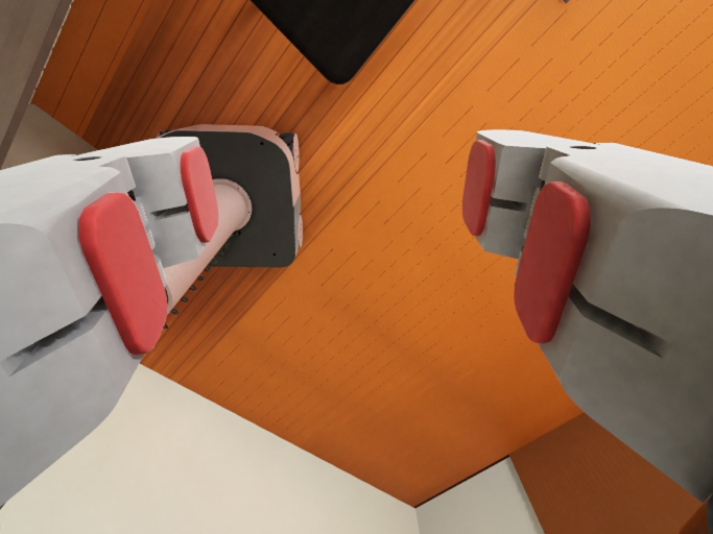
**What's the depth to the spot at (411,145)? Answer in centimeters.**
roughly 135.4 cm

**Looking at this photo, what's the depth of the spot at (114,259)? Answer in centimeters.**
roughly 5.8 cm

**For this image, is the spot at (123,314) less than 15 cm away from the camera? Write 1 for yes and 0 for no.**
1

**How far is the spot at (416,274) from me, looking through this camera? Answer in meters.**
roughly 1.627 m

